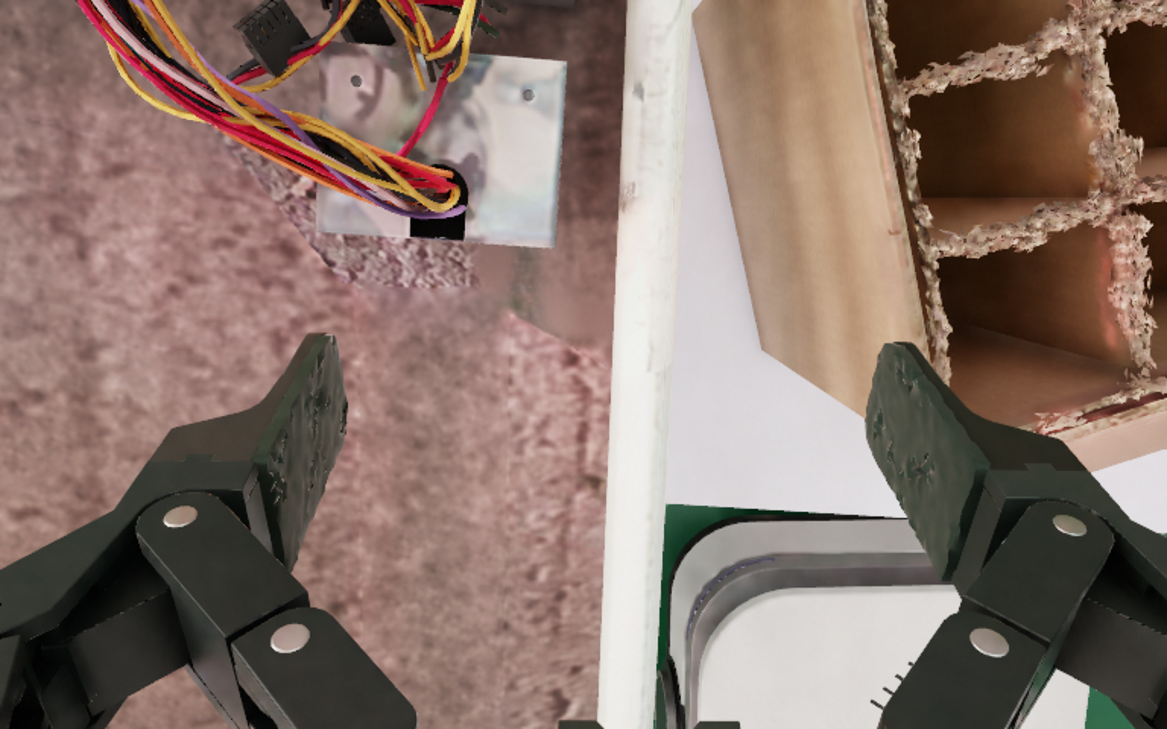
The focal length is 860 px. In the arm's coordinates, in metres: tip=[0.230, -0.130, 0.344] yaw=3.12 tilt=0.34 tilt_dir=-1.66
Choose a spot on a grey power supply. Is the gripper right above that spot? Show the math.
Grey power supply: at (417, 166)
Spot straight below the gripper: (563, 253)
Gap right in the image ≈ -0.053 m
Gap up in the image ≈ 0.037 m
Image right, in the arm's axes = (cos(yaw), sin(yaw)) = (cos(3.12), sin(3.12)) = (-1.000, 0.022)
Image up, in the arm's axes = (-sin(yaw), cos(yaw)) = (-0.022, -1.000)
Move = gap right · image right + gap up · image up = -0.053 · (-1.000, 0.022) + 0.037 · (-0.022, -1.000) = (0.052, -0.038) m
Target = tip + move = (0.230, -0.130) + (0.052, -0.038) = (0.282, -0.168) m
Length of the move = √(0.052² + (-0.038)²) = 0.064 m
Lined up (within 0.02 m)? 0.064 ≥ 0.02, so no
